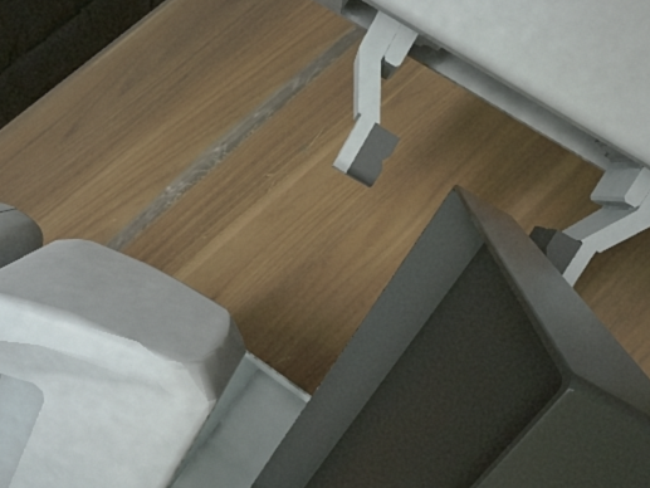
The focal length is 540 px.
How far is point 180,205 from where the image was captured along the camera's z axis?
1.704 ft

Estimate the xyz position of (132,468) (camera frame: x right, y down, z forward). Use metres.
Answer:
(-0.050, 0.059, 0.135)

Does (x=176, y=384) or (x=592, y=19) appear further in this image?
(x=592, y=19)

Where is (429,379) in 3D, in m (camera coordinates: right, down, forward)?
(0.030, 0.040, 0.157)

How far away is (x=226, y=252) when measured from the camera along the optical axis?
48.3 cm

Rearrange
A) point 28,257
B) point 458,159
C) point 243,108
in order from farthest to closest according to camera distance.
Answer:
point 243,108 → point 458,159 → point 28,257

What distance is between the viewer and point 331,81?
55.7 centimetres

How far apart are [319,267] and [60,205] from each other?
29.6 centimetres

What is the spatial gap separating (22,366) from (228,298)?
33.0 centimetres

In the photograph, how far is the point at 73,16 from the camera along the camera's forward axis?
622 mm

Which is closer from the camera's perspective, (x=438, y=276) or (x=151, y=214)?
(x=438, y=276)

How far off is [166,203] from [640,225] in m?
0.435

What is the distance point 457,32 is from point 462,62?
30 millimetres

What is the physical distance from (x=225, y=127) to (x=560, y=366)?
52.3 centimetres

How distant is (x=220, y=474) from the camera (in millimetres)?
387

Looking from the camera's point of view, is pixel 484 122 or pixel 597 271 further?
pixel 484 122

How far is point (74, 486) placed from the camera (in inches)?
5.53

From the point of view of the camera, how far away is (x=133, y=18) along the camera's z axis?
68.0 cm

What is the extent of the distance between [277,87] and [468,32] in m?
0.432

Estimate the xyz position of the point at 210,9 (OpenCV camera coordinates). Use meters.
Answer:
(-0.140, -0.284, 0.655)

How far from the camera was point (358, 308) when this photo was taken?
432 mm

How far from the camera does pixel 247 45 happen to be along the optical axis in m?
0.610

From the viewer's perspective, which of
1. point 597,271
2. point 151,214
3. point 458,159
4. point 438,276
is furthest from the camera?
point 151,214
